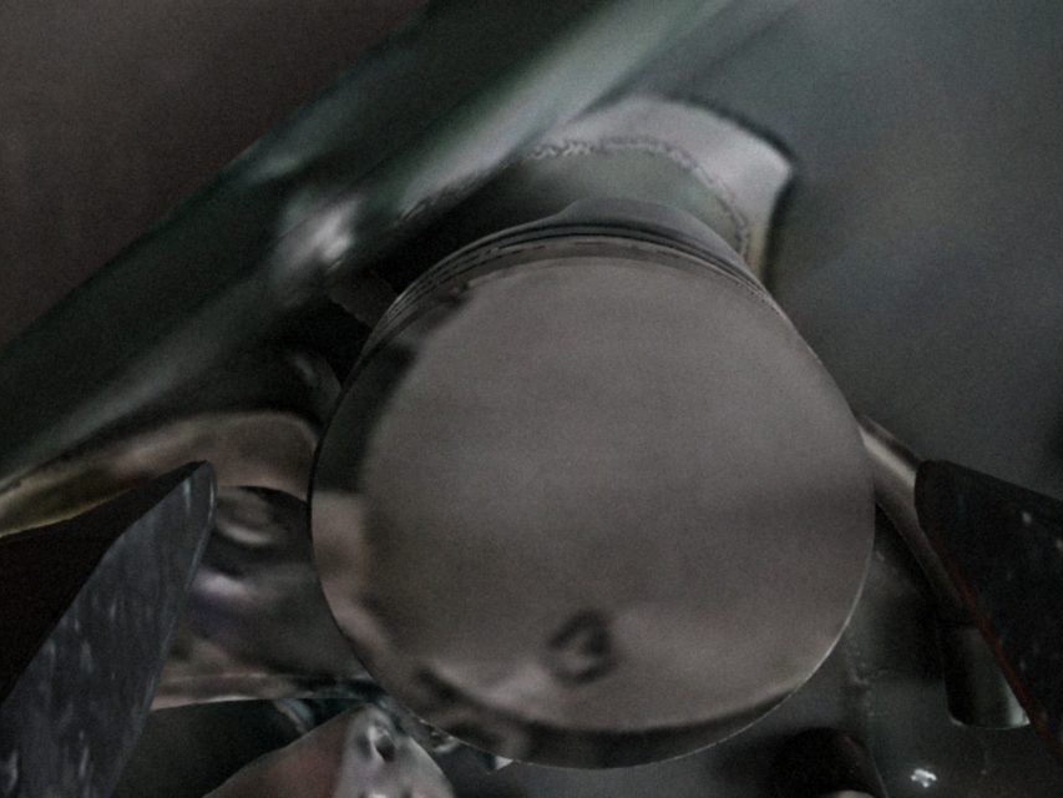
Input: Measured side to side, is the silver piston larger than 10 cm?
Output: No.
